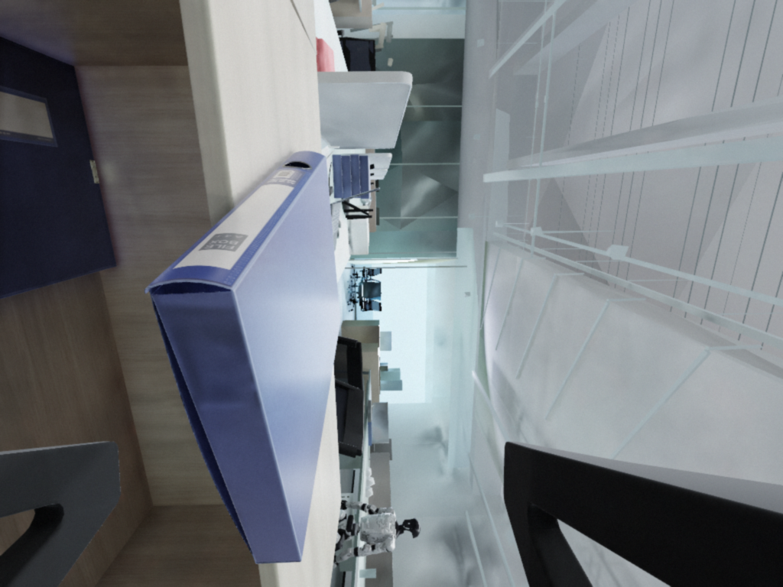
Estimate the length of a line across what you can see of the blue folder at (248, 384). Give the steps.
Actual span ≈ 25.2 cm
Edges: (233, 207), (264, 563)
Span in pixels = sqrt((264 - 233)^2 + (563 - 207)^2) = 357 px
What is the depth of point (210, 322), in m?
0.165
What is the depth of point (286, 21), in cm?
40.4
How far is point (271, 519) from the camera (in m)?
0.246
